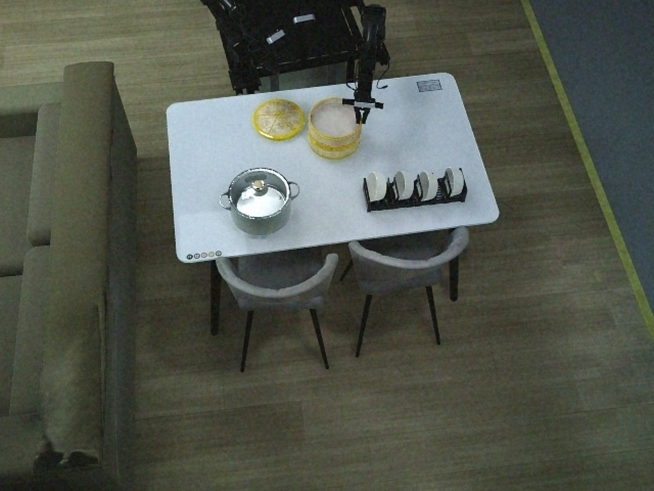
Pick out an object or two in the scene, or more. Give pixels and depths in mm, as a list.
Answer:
- electric cooking pot (286, 213): 2883 mm
- black bowl rack (408, 203): 2993 mm
- white bowl (374, 183): 2998 mm
- cookware (245, 188): 2858 mm
- bamboo steamer basket (316, 134): 3046 mm
- chair (419, 263): 2701 mm

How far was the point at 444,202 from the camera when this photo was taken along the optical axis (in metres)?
3.013

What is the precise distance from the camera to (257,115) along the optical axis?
10.578 feet

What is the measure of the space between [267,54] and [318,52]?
1.624ft

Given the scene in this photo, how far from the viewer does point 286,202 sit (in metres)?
2.853

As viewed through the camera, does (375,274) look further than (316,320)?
No

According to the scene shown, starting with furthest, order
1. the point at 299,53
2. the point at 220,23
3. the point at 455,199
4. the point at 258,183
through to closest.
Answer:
the point at 299,53, the point at 220,23, the point at 455,199, the point at 258,183

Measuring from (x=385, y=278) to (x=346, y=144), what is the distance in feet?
1.813

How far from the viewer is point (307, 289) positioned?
266.4 centimetres

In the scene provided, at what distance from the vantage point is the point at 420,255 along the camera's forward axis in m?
3.228

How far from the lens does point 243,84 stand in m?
3.345

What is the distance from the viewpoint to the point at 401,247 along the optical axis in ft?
10.656

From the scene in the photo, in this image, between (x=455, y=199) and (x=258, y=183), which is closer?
(x=258, y=183)

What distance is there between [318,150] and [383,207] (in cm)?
36.9

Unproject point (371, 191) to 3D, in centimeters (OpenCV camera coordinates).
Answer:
(17.2, -20.8, 299.8)

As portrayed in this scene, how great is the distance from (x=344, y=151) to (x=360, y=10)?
89.0 cm

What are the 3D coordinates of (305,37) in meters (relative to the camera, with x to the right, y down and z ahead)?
(-0.095, -0.901, 3.355)

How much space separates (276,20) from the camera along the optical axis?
3600 mm
